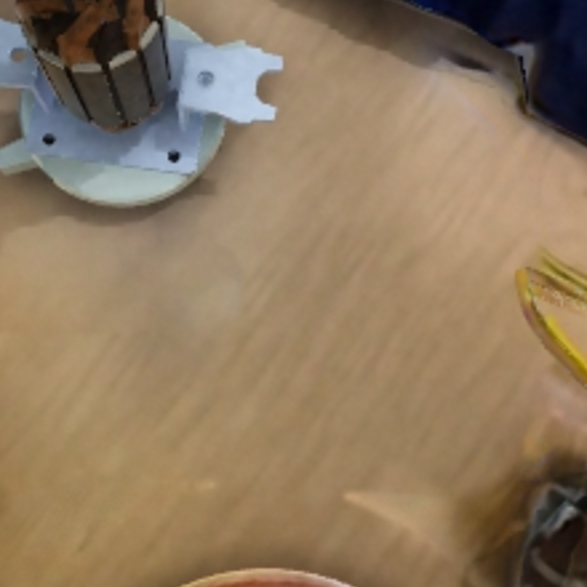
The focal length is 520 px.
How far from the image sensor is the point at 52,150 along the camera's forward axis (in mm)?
127

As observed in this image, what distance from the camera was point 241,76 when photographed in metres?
0.125

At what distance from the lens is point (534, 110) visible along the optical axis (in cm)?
16.0

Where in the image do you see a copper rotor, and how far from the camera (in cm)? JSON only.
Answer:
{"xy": [97, 60], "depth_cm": 9.7}

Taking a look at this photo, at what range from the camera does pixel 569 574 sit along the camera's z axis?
0.133m

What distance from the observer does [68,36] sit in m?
0.091
